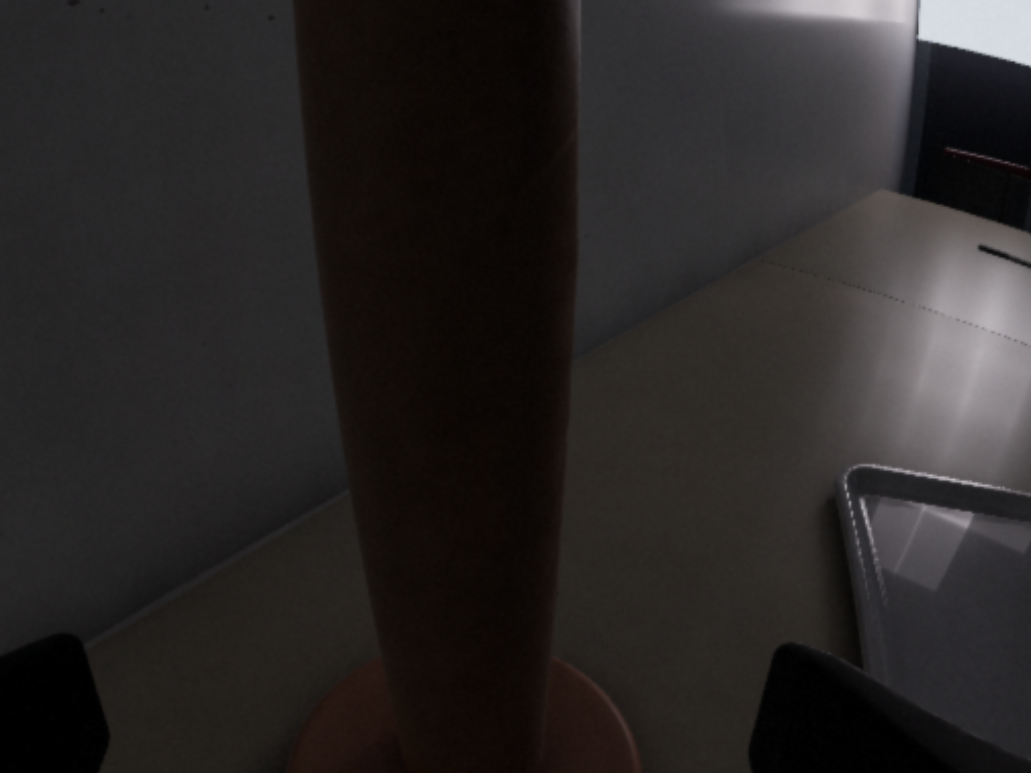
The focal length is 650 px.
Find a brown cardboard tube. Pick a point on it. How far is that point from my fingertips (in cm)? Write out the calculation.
Where the fingertips would meet: pixel (406, 724), depth: about 8.4 cm
Brown cardboard tube: pixel (463, 121), depth: about 8.6 cm
Ahead = object depth - fingertip depth = 8.6 - 8.4 = 0.2 cm
Right of the fingertips: about 0.8 cm
Down from the fingertips: about -8.5 cm
Straight-line distance = sqrt(ahead^2 + right^2 + down^2) = sqrt(0.2^2 + 0.8^2 + (-8.5)^2) = 8.5 cm
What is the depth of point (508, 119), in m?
0.087
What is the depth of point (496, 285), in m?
0.100
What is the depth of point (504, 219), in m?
0.095
